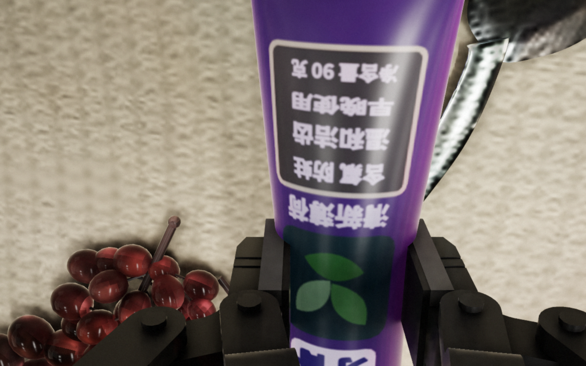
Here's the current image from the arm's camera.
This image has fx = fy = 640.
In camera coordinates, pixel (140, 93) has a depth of 23.0 centimetres.
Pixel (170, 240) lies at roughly 24.6 centimetres from the camera.
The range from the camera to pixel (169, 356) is 11.8 centimetres.
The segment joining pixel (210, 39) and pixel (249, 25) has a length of 1.5 centimetres.
